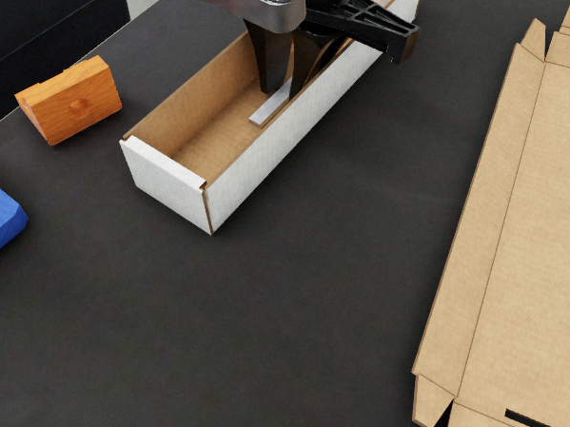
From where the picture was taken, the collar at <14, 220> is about 37 cm away.
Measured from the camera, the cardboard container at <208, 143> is 42 cm away.
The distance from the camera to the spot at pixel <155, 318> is 35 cm.
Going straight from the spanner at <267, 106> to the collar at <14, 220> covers 19 cm.
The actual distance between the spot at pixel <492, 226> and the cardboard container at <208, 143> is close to 20 cm.
